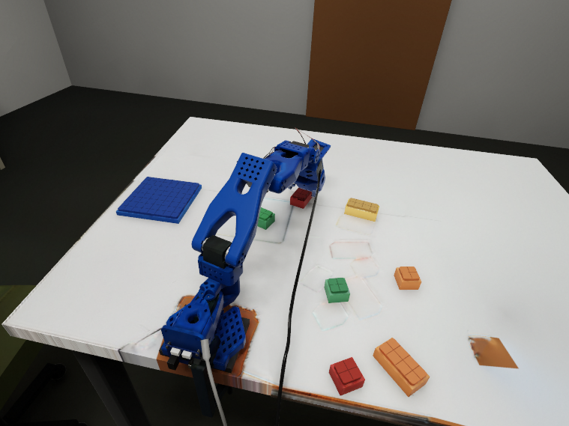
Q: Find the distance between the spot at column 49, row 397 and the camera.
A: 1108 mm
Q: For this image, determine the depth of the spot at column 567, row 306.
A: 552 mm
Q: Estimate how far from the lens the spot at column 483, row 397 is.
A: 434 mm
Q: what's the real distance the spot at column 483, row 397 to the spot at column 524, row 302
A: 201 mm
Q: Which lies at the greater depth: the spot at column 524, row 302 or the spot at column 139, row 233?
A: the spot at column 139, row 233
